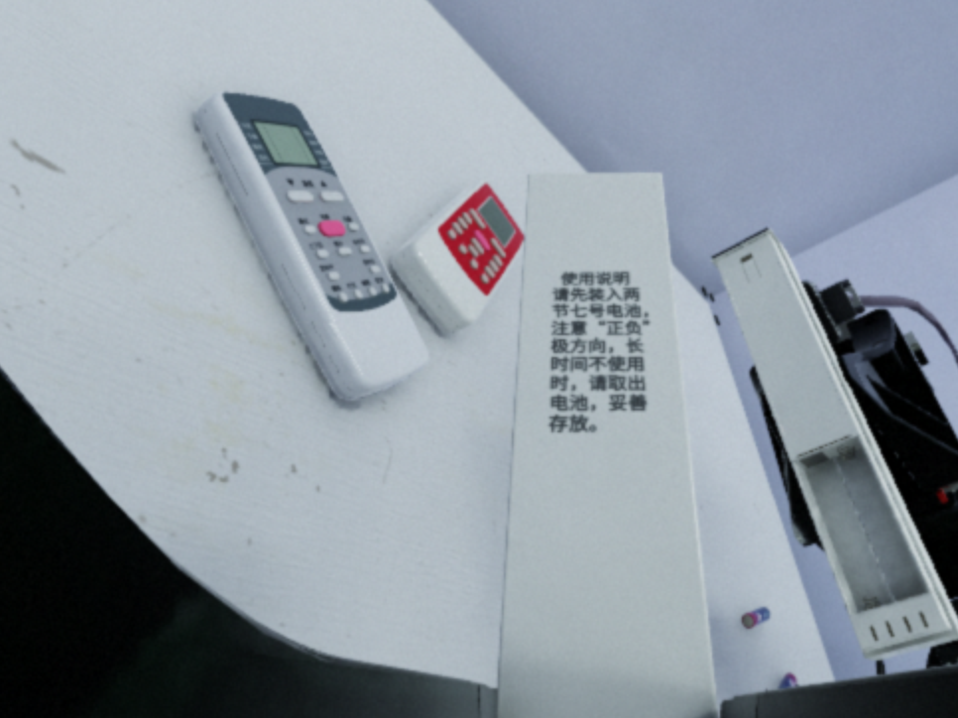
Query: Give me the longest visible dimension of the slim white remote control seen at (794, 356). No need to be exact.
Result: Approx. 15 centimeters
Query: i wonder if the slim white remote control seen at (794, 356) is wider than 1 centimeter
Reply YES or NO.
Result: YES
Query: Compute the real length of the white remote control seen at (258, 135). No need to be exact.
Result: Approx. 13 centimeters
